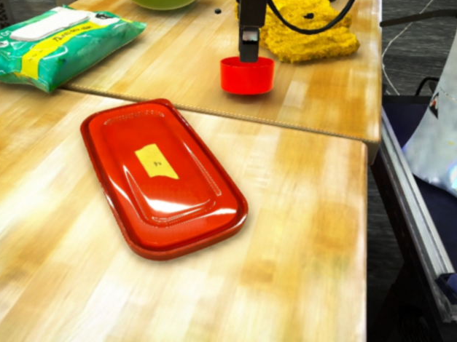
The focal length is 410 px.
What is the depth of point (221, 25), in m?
0.74
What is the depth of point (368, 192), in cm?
184.7
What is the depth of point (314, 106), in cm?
53.6
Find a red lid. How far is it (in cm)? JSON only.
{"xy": [171, 211], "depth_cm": 36.5}
